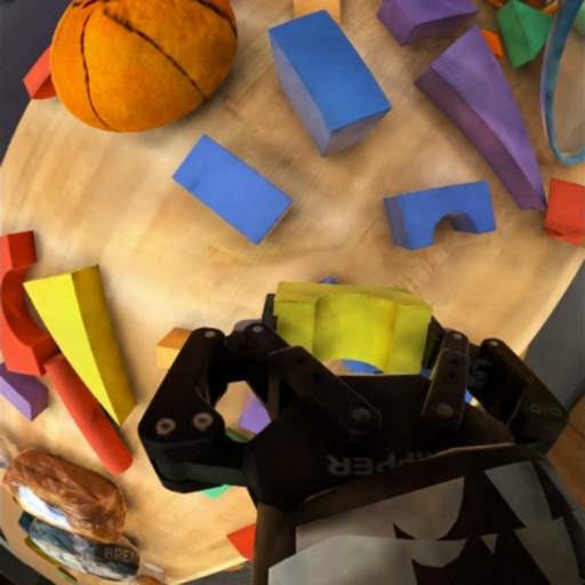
Estimate how far from the lens the blue rectangular block at (299, 48) is.
Options: 4.8 inches | 2.3 inches
Answer: 4.8 inches
From the camera, how far is the purple wedge at (467, 99)?
Options: 10.3 inches | 2.2 inches | 6.1 inches | 3.6 inches
Answer: 6.1 inches
Which has the larger distance to the camera, the point at (87, 78) or the green block at (518, 42)?
Options: the point at (87, 78) | the green block at (518, 42)
Answer: the green block at (518, 42)
Could you estimate how far the point at (342, 365) is from the camera?
Options: 18.6 inches | 9.8 inches
Answer: 9.8 inches
